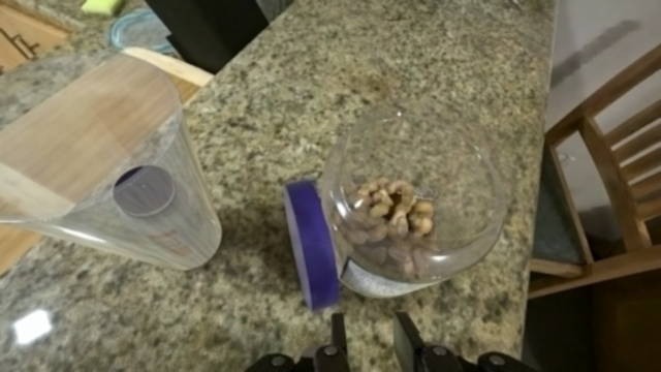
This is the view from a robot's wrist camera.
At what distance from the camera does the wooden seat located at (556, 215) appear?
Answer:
About 750 millimetres.
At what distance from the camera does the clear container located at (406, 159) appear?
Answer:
About 281 millimetres.
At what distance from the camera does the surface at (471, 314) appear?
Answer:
About 293 millimetres.
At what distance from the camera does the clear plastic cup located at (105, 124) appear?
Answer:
About 211 millimetres.
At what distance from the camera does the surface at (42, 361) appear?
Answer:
About 247 millimetres.
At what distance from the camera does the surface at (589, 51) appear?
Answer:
About 805 millimetres.
